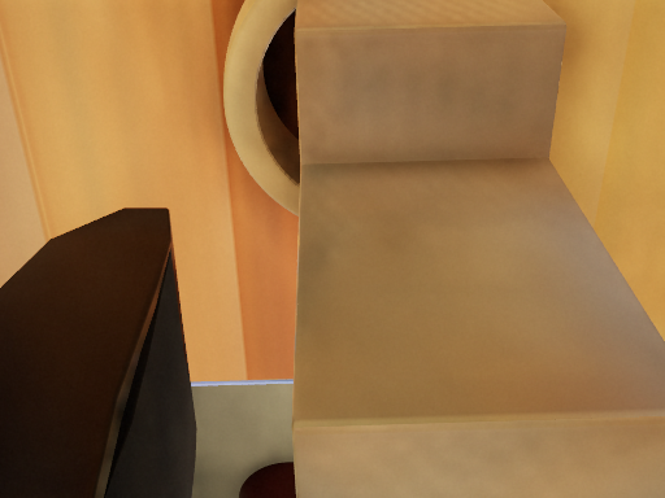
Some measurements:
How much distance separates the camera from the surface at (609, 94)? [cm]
11.5 cm.
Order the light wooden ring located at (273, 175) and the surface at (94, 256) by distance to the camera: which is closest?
The surface at (94, 256).
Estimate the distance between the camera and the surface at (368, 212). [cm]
7.6 cm.
